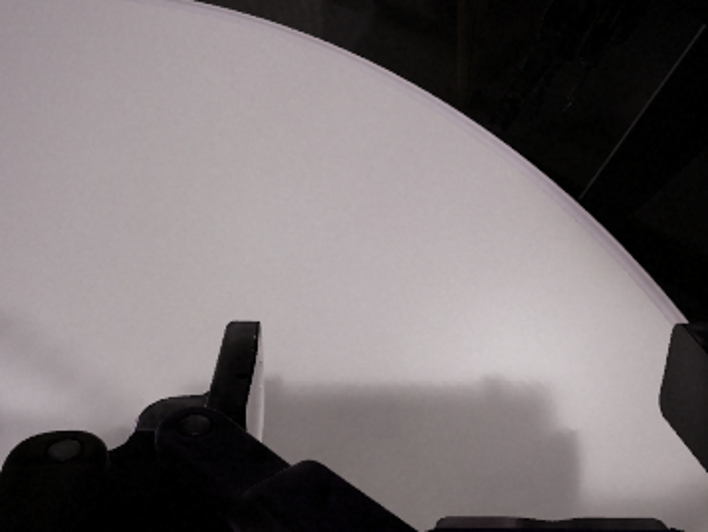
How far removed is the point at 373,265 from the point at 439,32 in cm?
124.5

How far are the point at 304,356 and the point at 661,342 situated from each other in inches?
6.69

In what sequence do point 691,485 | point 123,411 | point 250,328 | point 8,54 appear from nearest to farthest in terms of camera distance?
point 250,328 → point 691,485 → point 123,411 → point 8,54

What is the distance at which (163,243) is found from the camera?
1.311 feet

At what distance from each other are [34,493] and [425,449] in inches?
11.34

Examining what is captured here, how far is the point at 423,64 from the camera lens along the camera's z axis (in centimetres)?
152.3

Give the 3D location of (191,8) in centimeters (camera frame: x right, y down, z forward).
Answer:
(-9.1, -14.4, 42.0)

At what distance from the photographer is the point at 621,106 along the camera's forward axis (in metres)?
1.46

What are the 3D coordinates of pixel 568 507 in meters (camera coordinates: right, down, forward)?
(0.099, 0.112, 0.358)

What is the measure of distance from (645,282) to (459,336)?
9.1cm

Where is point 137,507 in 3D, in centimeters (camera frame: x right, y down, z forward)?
(-3.1, 3.5, 10.8)

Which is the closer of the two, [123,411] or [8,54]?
[123,411]

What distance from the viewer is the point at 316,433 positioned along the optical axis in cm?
37.5

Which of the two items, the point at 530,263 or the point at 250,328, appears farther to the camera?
the point at 530,263

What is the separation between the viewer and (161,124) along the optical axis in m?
0.41

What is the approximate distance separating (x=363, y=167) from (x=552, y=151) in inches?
44.97

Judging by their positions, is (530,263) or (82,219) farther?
(82,219)

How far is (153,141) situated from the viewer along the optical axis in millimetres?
410

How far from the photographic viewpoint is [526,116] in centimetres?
148.0

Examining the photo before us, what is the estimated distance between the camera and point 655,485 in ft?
1.17

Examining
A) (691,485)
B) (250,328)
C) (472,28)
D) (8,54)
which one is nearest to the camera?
(250,328)

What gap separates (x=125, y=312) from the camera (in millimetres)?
396

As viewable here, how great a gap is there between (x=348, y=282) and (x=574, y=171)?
3.802 feet
